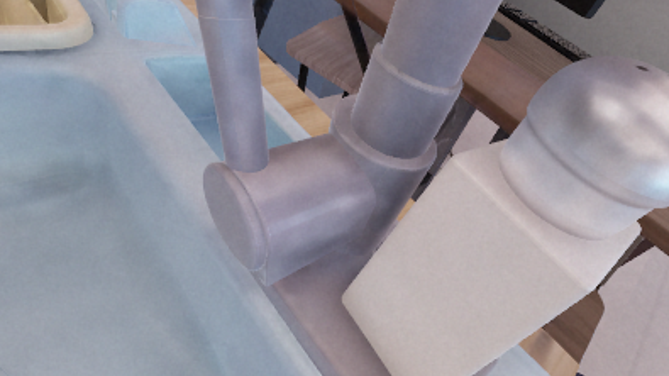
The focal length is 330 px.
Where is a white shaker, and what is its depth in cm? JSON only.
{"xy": [627, 126], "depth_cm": 4.0}
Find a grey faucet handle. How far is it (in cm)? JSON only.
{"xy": [237, 82], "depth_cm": 5.6}
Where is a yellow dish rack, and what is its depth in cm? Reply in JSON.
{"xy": [38, 16], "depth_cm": 14.4}
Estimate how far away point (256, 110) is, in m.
0.06
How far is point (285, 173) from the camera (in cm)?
6.9
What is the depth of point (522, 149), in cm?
5.1
